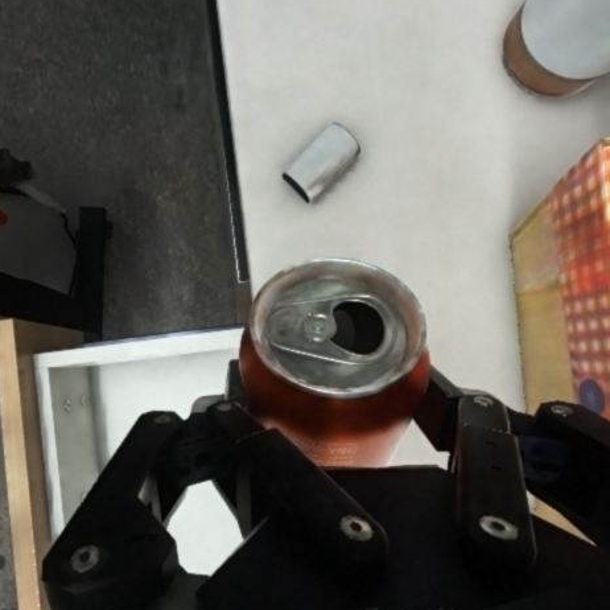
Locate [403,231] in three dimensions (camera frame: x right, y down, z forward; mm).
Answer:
(64, -49, 315)

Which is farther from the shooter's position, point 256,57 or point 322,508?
point 256,57

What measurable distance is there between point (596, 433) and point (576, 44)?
275mm

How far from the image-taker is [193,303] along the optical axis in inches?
44.29

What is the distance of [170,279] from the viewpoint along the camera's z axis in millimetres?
1123

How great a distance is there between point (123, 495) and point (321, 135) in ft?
0.913

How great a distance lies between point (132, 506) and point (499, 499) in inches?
2.90

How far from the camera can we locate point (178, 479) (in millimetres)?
108

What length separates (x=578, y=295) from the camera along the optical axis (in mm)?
249

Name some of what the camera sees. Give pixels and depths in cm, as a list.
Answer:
- small silver-grey cylinder (299, 173): 29.1 cm

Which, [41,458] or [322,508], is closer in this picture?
[322,508]

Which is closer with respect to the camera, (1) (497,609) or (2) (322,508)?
(1) (497,609)

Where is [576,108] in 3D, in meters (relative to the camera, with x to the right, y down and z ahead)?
(0.186, -0.136, 0.350)

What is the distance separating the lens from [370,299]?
141mm

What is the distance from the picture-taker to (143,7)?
1226 mm

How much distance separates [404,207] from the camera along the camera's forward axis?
0.318 metres

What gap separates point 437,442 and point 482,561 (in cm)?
7.0

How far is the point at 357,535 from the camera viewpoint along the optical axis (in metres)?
0.070
